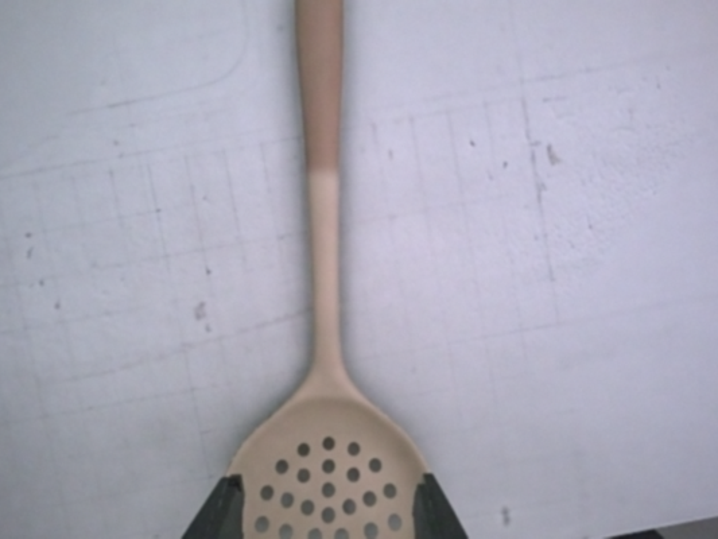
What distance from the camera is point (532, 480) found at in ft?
0.731

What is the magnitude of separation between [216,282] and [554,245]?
0.178 m

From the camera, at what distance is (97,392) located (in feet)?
0.682

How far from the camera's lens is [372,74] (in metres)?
0.209

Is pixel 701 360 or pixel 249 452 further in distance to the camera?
pixel 701 360

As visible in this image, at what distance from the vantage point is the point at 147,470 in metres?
0.211

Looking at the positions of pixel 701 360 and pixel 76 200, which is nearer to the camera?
pixel 76 200

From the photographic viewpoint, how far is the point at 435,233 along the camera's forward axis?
21.4cm

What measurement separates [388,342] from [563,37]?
0.182 meters

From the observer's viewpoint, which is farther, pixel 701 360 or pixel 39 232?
pixel 701 360

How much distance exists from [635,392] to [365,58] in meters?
0.227

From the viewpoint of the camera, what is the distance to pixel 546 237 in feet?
0.713

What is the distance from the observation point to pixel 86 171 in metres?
0.203

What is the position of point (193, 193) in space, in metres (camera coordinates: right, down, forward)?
(-0.086, -0.039, 0.206)

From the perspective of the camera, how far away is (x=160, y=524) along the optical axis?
0.698 feet

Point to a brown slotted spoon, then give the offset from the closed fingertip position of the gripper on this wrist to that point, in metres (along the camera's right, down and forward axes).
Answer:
[377, 433], offset (0.018, 0.024, 0.098)

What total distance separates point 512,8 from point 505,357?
18.1cm

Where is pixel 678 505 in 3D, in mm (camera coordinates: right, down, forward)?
(174, 129, 228)
